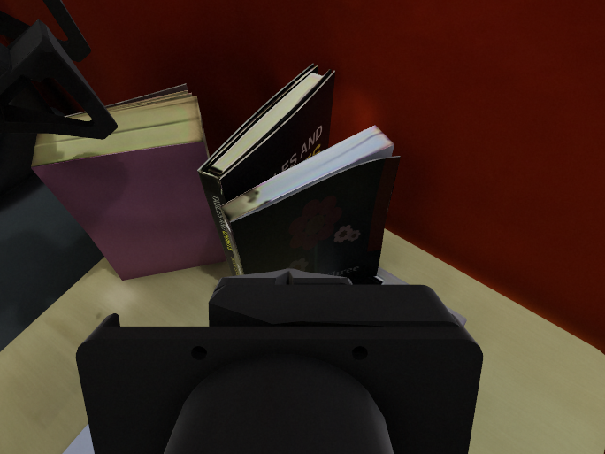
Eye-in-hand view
(1) Range to the black book located at (294, 228)? Round it. Spell it out.
Solution: Thirty-one centimetres.
(2) Range to pixel (399, 212)? Round it. Spell it out.
Solution: Forty-seven centimetres.
(3) Range to pixel (130, 358)? Round it. Spell it out.
Solution: Ten centimetres.
(4) Range to pixel (462, 80)? Round it. Spell it out.
Solution: Thirty centimetres.
